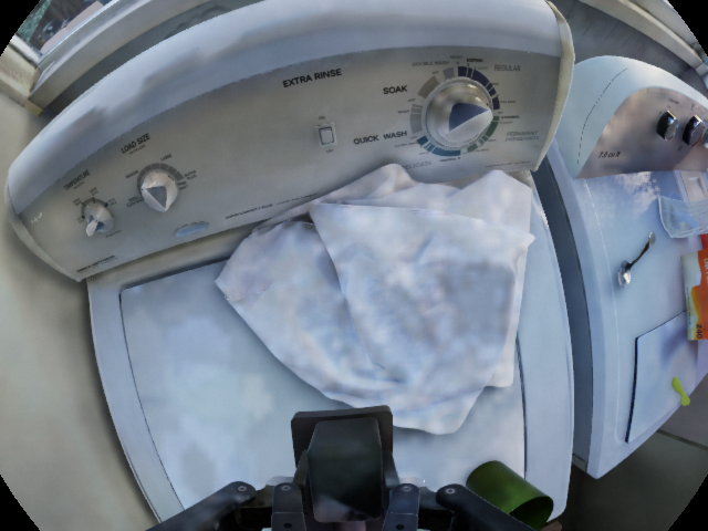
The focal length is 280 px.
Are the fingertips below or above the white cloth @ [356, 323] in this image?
below
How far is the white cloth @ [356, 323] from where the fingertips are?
12.7 centimeters
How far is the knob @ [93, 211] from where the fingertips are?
32.6 centimeters
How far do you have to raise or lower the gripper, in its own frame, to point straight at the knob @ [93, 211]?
up: 17.9 centimeters
